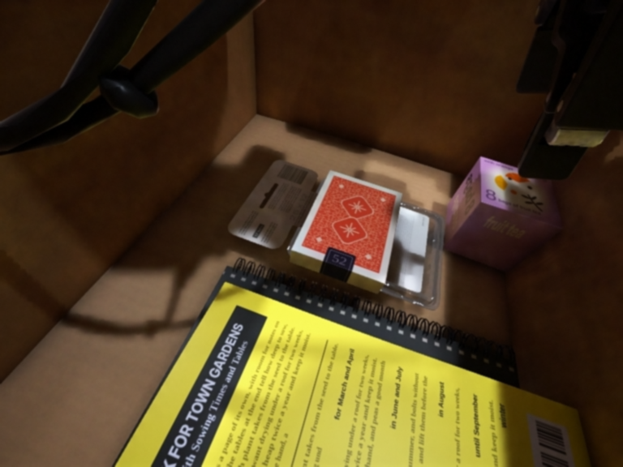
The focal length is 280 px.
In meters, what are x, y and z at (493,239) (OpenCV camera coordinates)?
(0.151, 0.005, 0.235)

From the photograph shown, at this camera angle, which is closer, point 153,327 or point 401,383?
point 401,383

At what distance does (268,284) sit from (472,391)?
0.138 m

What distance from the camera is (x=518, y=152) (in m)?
0.293

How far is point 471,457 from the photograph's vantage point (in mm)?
133

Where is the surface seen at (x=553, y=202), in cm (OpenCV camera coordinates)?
(19.2, -2.5, 22.5)

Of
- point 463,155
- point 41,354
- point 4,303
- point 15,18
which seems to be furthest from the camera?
point 463,155

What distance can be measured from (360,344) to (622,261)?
0.152 meters

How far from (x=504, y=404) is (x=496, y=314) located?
0.099 m

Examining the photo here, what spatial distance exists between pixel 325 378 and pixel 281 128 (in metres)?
0.290

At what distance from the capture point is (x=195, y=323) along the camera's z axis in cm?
18.6

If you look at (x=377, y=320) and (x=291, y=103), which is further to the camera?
(x=291, y=103)

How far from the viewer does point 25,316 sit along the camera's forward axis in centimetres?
16.6

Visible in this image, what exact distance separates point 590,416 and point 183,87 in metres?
0.330

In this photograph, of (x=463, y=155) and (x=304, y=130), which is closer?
(x=463, y=155)

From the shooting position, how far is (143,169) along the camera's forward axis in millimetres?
213

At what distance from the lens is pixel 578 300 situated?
0.573 feet

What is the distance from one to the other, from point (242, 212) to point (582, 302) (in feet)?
0.775

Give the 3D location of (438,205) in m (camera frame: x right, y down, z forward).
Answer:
(0.135, -0.030, 0.301)

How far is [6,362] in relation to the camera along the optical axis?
0.165m

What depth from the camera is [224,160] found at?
0.992 ft

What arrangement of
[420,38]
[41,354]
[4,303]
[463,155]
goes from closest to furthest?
1. [4,303]
2. [41,354]
3. [420,38]
4. [463,155]

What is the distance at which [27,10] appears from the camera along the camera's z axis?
12.1cm
